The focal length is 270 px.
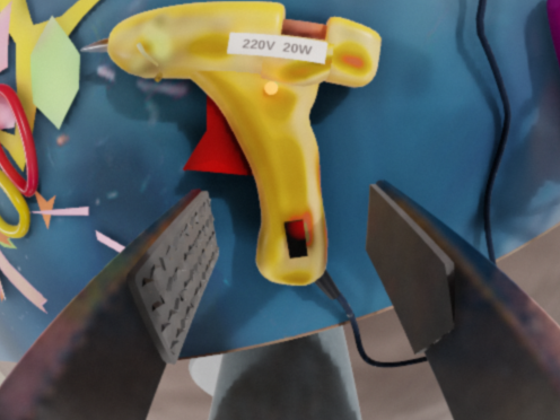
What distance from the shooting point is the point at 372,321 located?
3.574ft

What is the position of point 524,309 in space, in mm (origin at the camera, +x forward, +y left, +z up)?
(23, -33, -13)

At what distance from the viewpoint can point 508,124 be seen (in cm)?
9.5

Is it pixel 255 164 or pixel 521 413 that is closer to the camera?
pixel 521 413

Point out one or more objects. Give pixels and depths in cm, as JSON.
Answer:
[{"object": "green paper scrap", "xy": [52, 54], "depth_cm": 8.9}, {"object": "dark cord", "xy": [496, 69], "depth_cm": 8.3}, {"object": "paper cutout", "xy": [25, 95], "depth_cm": 9.7}, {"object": "scissors", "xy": [7, 176], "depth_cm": 10.7}, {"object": "yellow glue gun", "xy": [269, 68], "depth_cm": 7.8}]

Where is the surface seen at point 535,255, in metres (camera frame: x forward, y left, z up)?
(0.956, -1.368, -0.232)

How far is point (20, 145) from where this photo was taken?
10.7 cm

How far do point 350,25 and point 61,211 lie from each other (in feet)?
0.561

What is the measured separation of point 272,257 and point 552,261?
1843 millimetres

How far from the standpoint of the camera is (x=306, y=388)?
0.212 metres

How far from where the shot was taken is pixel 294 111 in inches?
3.34

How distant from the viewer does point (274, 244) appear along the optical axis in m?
0.101

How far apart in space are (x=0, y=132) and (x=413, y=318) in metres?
0.235

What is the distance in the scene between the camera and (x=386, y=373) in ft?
4.096

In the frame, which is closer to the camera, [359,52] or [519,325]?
[519,325]

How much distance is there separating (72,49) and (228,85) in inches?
3.77

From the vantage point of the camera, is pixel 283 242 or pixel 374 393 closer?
pixel 283 242

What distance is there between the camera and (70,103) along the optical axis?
0.326 ft
